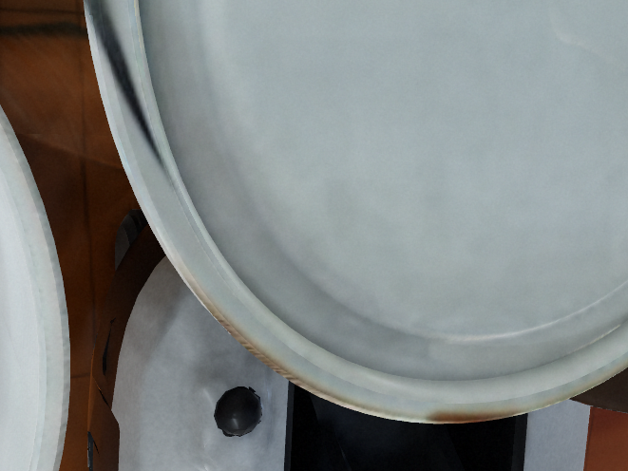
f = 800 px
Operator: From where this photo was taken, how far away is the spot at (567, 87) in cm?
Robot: 29.1
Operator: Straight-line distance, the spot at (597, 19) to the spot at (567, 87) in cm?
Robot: 2.6
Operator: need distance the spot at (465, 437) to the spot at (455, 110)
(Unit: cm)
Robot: 79.9
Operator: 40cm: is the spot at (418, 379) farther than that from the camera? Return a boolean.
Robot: False
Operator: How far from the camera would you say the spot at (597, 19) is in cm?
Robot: 28.9
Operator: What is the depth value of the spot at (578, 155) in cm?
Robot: 30.0
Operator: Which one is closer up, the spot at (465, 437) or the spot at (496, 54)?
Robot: spot at (496, 54)
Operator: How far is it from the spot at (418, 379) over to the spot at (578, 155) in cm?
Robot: 10.3
